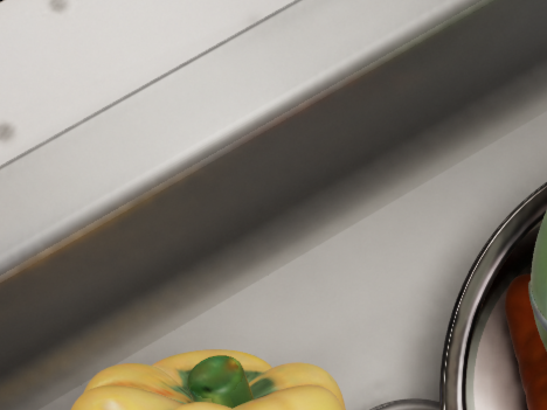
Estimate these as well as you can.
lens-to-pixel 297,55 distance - 172 millimeters
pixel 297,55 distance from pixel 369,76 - 14 millimeters
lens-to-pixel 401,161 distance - 238 millimeters
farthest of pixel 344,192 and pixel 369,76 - pixel 344,192
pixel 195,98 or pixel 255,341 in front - pixel 195,98
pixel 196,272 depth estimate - 230 millimeters
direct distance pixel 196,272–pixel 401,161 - 52 millimeters
